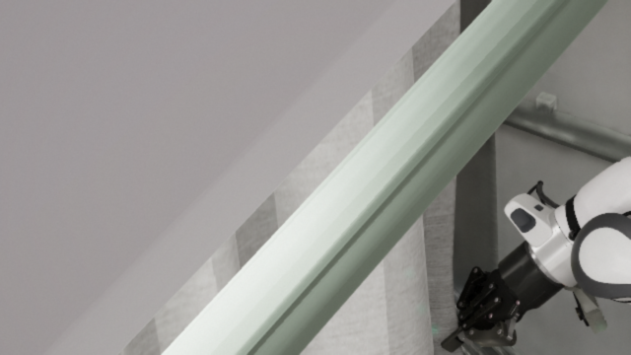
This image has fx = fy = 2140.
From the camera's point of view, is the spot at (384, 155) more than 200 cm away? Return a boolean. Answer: false
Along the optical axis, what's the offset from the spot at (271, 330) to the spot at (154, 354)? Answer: 97.5 cm
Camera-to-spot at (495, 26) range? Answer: 127.6 cm
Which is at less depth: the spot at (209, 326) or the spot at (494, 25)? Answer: the spot at (209, 326)
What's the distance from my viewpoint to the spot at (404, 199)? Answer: 118.7 cm
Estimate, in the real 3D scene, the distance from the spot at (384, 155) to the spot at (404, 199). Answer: 2.9 cm
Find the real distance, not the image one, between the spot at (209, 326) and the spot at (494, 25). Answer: 29.0 cm
